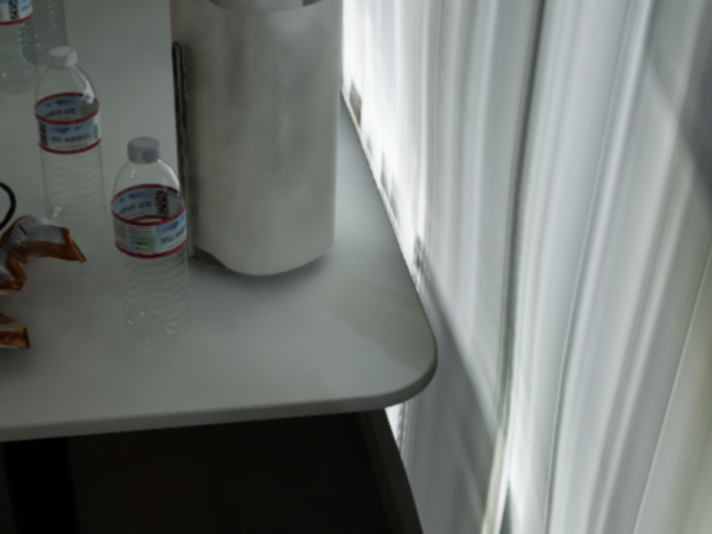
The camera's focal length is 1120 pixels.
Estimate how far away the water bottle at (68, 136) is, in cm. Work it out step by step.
Real span ≈ 17.9 cm
Edge pixels: (64, 68), (75, 234)
Span in pixels = √((75 − 64)² + (234 − 68)²) = 166 px
Depth = focal length × real span ÷ span in pixels = 1120 × 17.9 ÷ 166 = 120.8 cm
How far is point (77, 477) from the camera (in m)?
1.92
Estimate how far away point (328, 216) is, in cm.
111.1
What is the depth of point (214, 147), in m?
1.05
